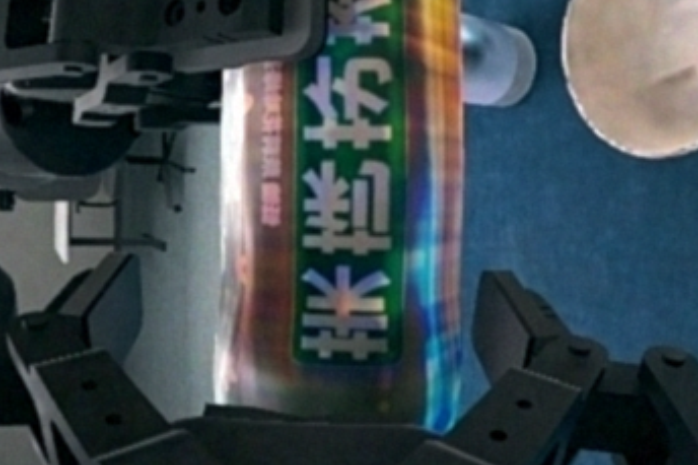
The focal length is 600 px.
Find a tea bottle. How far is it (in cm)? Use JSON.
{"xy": [372, 145], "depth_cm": 11.9}
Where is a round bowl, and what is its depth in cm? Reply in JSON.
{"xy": [654, 49], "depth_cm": 29.8}
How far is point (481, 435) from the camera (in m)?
0.07
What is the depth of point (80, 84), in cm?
16.5
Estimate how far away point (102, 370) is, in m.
0.08
